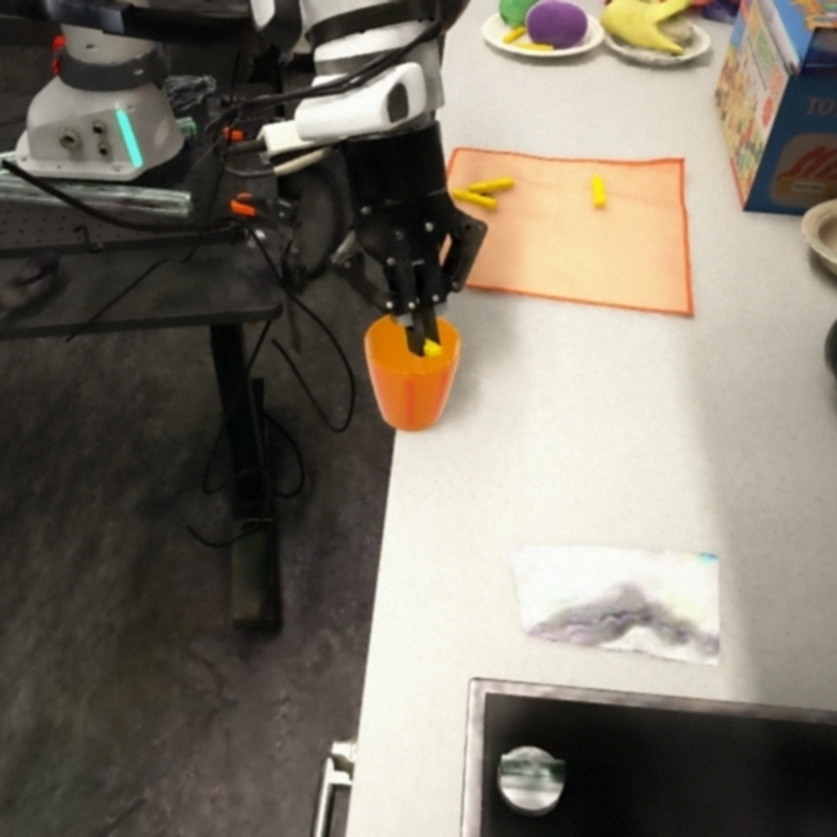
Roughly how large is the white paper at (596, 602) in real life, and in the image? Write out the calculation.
True size ≈ 14.4 cm
Opposite edges: (518, 598), (719, 609)
Size in pixels = √((719 - 518)² + (609 - 598)²) = 201 px
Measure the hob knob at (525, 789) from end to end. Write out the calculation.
True size ≈ 4.0 cm
Opposite edges: (518, 813), (539, 749)
Size in pixels = √((539 - 518)² + (813 - 749)²) = 67 px
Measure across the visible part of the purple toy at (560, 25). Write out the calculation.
True size ≈ 8.7 cm
Opposite edges: (525, 25), (588, 25)
Size in pixels = 588 - 525 = 63 px
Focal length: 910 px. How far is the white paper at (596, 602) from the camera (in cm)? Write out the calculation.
Distance from the camera = focal length · true size / size in pixels = 910 · 14.4 / 201 = 65.2 cm
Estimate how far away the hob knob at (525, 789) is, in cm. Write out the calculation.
Distance from the camera = focal length · true size / size in pixels = 910 · 4.0 / 67 = 54.3 cm
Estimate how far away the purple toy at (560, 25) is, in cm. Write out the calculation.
Distance from the camera = focal length · true size / size in pixels = 910 · 8.7 / 63 = 125.7 cm
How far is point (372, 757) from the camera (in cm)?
57.6
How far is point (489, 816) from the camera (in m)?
0.55
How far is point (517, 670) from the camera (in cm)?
62.1
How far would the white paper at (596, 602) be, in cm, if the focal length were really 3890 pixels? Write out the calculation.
Distance from the camera = focal length · true size / size in pixels = 3890 · 14.4 / 201 = 278.7 cm
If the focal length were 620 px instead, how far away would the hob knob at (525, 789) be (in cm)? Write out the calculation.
Distance from the camera = focal length · true size / size in pixels = 620 · 4.0 / 67 = 37.0 cm
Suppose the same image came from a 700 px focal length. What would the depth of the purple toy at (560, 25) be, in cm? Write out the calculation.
Distance from the camera = focal length · true size / size in pixels = 700 · 8.7 / 63 = 96.7 cm
